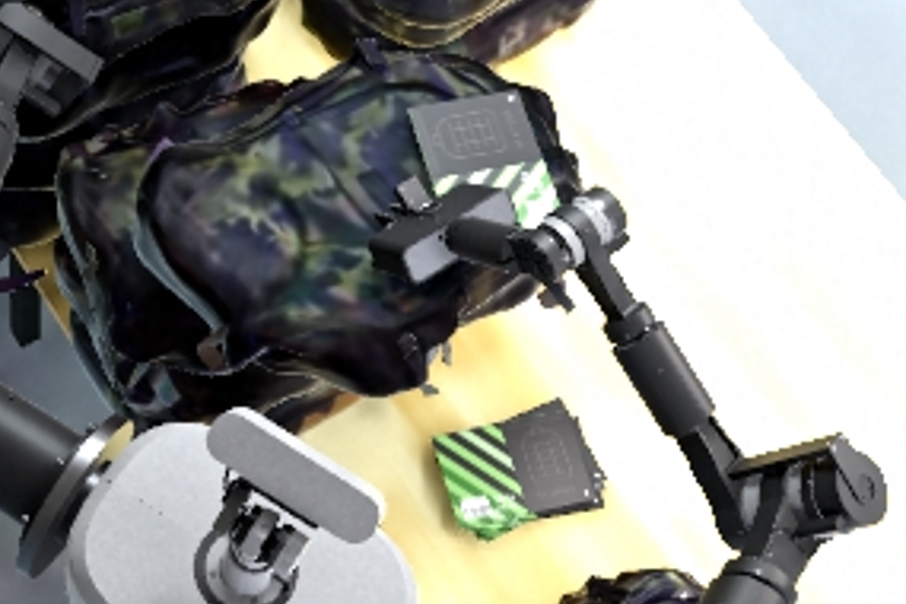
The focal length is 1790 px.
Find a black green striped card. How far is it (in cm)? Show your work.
Pixel: (481, 472)
Endpoints: (445, 483), (581, 452)
Size in pixels = sqrt((581 - 445)^2 + (483 - 452)^2) = 139 px
Physical size ≈ 20.2 cm
Distance = focal length * physical size / size in pixels = 1790 * 20.2 / 139 = 260.1 cm
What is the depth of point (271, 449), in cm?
143.3
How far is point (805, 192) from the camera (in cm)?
271.3
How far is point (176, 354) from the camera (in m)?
2.174
